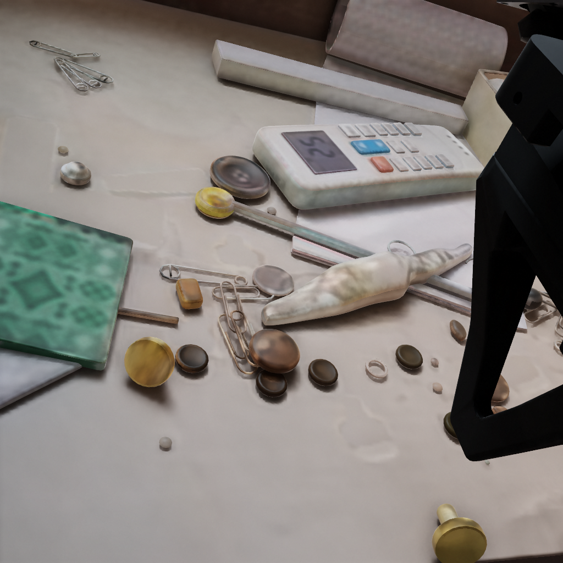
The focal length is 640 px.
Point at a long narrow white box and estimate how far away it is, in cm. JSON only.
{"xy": [238, 71], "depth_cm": 40.5}
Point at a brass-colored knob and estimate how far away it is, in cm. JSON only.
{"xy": [469, 544], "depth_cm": 21.1}
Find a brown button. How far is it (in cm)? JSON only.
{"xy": [279, 347], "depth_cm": 25.1}
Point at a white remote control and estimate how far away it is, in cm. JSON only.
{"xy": [314, 177], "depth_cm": 32.8}
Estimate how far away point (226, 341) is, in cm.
25.4
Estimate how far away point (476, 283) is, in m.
0.16
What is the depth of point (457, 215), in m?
0.38
